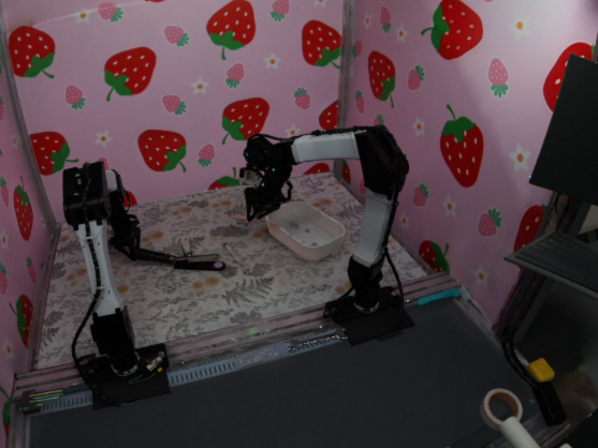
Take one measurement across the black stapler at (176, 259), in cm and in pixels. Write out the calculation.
True span: about 26.8 cm
Edges: (136, 256), (225, 264)
Span in the image = sqrt((225 - 136)^2 + (264 - 256)^2) = 89 px
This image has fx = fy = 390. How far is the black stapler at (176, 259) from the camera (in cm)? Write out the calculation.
Distance = focal length * true span / span in the image = 390 * 26.8 / 89 = 117.4 cm
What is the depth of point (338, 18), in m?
1.21
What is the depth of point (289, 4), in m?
1.13
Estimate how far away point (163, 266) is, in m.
1.12
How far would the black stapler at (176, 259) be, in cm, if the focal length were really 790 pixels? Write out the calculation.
Distance = focal length * true span / span in the image = 790 * 26.8 / 89 = 237.9 cm
